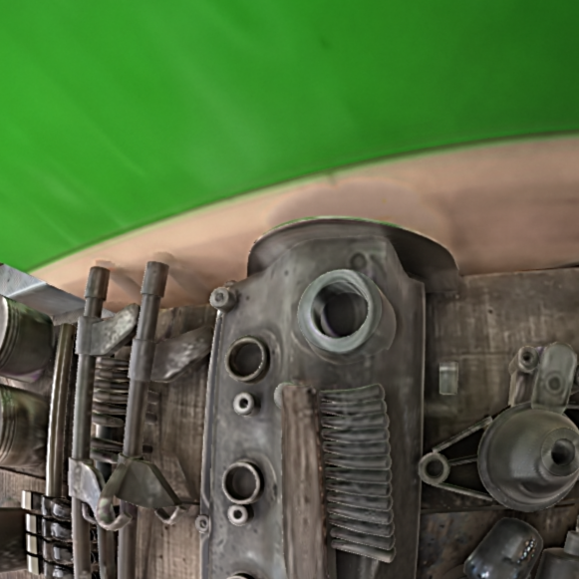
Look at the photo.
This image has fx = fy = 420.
Which object, the spot at pixel (x=567, y=193) or the shift fork rod located at (x=132, y=486), has more distance to the camera? Reply in plain English.
Of the spot at pixel (x=567, y=193) and the shift fork rod located at (x=132, y=486), the one with the larger depth is the shift fork rod located at (x=132, y=486).
How far back from the lens is the spot at pixel (x=264, y=184)? Reply in plain English.
Seen from the camera, the spot at pixel (x=264, y=184) lies at a depth of 9 inches.
Is it the spot at pixel (x=419, y=396) or the long narrow bar located at (x=302, y=539) that's farther from the camera? Reply in plain English.
Out of the spot at pixel (x=419, y=396) and the long narrow bar located at (x=302, y=539), the one further from the camera is the spot at pixel (x=419, y=396).
Range to the spot at pixel (x=276, y=144)? Reply in plain English.
The camera sees the spot at pixel (x=276, y=144) at a depth of 8 inches.
Between the long narrow bar located at (x=302, y=539) and the spot at pixel (x=419, y=396), what's the distance? Reply in plain English.
The Euclidean distance from the long narrow bar located at (x=302, y=539) to the spot at pixel (x=419, y=396) measures 4 inches.
I want to know how far the spot at pixel (x=539, y=318) is from the camera. Reply in plain English.
Looking through the camera, the spot at pixel (x=539, y=318) is about 9 inches away.
